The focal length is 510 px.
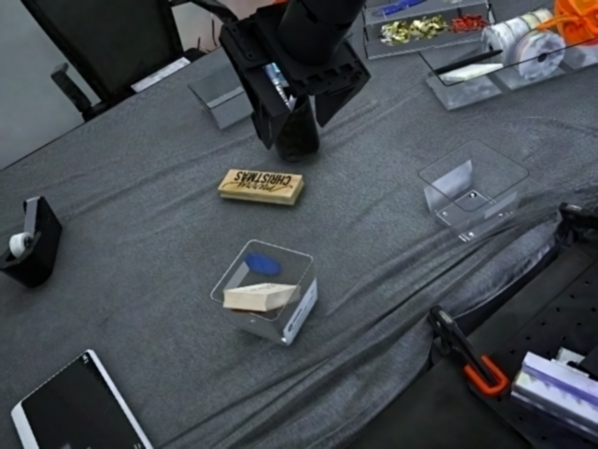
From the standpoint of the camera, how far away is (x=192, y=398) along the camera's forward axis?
623mm

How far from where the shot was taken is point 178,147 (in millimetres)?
1007

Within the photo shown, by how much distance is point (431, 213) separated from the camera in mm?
733

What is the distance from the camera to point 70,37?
1.65 m

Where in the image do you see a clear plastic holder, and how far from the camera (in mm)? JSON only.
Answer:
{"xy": [438, 187], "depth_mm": 708}

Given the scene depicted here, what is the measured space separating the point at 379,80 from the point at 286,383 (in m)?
0.64

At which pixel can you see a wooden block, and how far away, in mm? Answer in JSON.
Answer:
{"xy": [275, 184], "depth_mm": 819}

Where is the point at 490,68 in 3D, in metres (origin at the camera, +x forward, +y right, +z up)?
(0.814, 0.304, 0.248)

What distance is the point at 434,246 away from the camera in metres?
0.68

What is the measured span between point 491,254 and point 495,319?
3.26 inches

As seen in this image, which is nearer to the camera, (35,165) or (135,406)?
(135,406)

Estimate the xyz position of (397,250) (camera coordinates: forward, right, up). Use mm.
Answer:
(705, 136, -35)

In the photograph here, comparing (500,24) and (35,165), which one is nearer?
(500,24)

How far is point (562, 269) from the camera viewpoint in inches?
24.71

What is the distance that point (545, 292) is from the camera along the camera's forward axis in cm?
61.3

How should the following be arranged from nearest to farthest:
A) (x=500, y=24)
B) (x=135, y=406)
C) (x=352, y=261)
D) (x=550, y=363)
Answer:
1. (x=550, y=363)
2. (x=135, y=406)
3. (x=352, y=261)
4. (x=500, y=24)

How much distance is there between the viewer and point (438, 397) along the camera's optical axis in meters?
0.56

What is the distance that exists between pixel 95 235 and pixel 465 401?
651 mm

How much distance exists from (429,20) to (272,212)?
1.822ft

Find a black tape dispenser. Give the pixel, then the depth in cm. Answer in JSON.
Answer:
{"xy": [49, 226], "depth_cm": 87.2}
